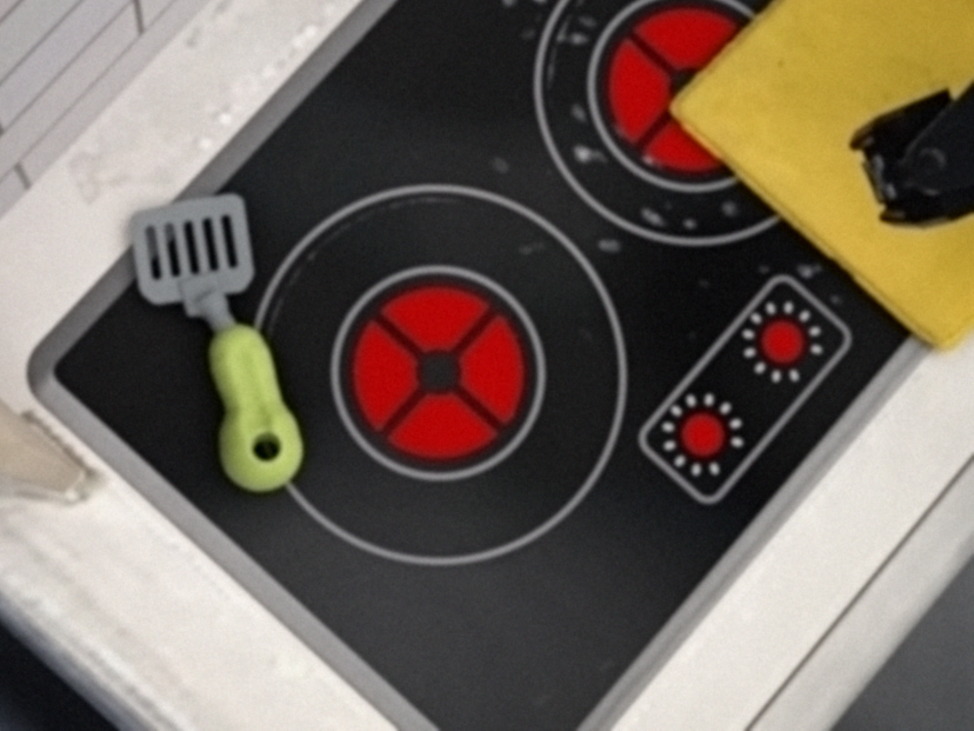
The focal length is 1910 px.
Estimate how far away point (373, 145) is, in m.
0.571
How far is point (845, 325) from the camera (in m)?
0.575
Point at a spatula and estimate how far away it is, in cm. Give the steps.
Pixel: (239, 393)
Opposite edges: (180, 201), (249, 488)
Span in the image = √((249 − 180)² + (488 − 201)²) = 295 px
Real span ≈ 8.8 cm
Distance from the camera = focal length × real span ÷ span in the image = 1910 × 8.8 ÷ 295 = 57.0 cm
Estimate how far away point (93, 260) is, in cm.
56.1
